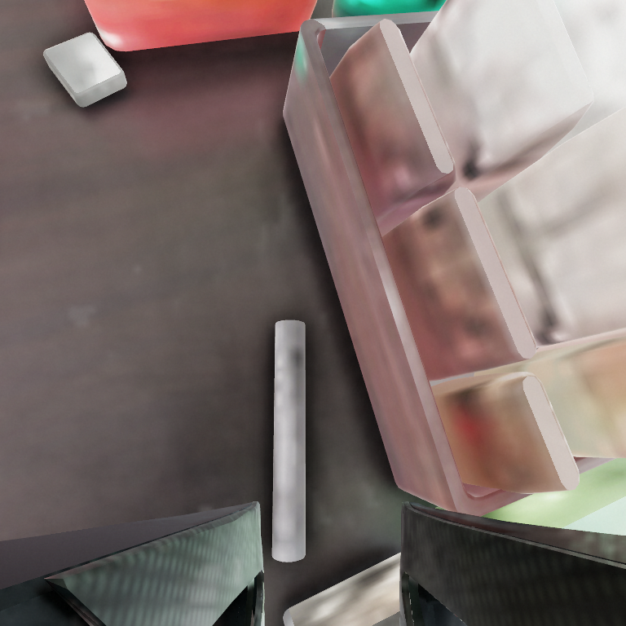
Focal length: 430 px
For the jaws to reach the reddish-brown tray at column 407, row 437, they need to travel 2 centimeters right, 0 centimeters up and 5 centimeters forward.
The TCP, moving up or down in the tool frame to center on the small grey block, needs to go 12 centimeters up.
In the camera picture, the jaws need to travel toward the point at column 430, row 93 by going up.
Along where the gripper points, the separation between its tips and the point at column 293, row 121 is 8 centimeters.
Counting only the direction the gripper points, the point at column 430, row 93 is ahead of the jaw tips by 6 centimeters.
Using the gripper's own axes, the move from the fingertips to the point at column 551, row 134 is 6 centimeters right, 8 centimeters up and 4 centimeters forward.
